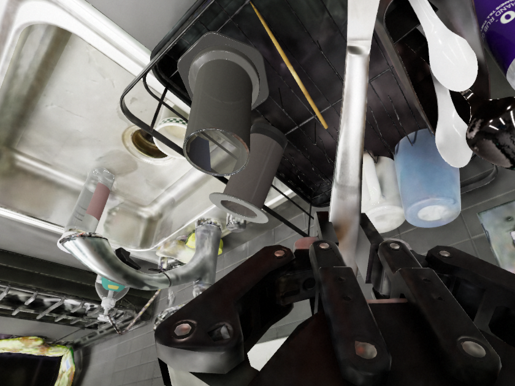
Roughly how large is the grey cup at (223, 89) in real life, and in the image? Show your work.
Actual span ≈ 14.6 cm
Edges: (220, 33), (229, 175)
Span in the image = √((229 - 220)² + (175 - 33)²) = 142 px
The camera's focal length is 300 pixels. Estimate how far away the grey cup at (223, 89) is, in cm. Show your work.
Depth = focal length · actual span / span in the image = 300 · 14.6 / 142 = 30.8 cm
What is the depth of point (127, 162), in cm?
71.5
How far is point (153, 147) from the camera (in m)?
0.738
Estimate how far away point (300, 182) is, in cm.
56.8
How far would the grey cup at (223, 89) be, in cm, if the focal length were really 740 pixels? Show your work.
Depth = focal length · actual span / span in the image = 740 · 14.6 / 142 = 76.1 cm
